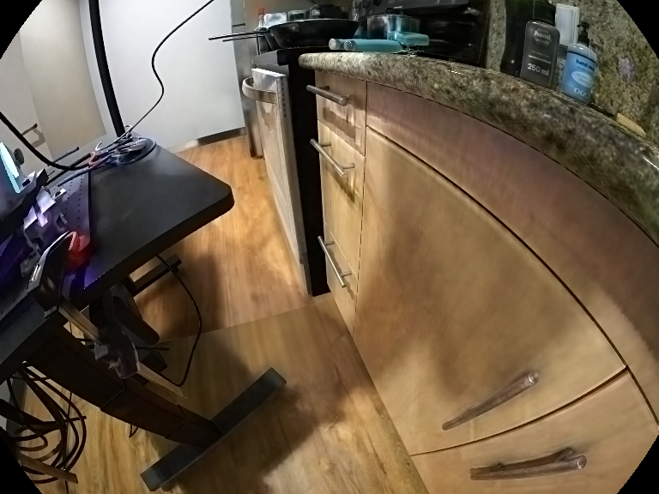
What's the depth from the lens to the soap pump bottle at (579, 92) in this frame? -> about 27.3 cm
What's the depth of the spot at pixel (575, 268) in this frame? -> about 11.7 cm
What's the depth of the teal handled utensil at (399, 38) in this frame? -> about 34.8 cm
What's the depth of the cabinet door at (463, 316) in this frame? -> about 25.2 cm
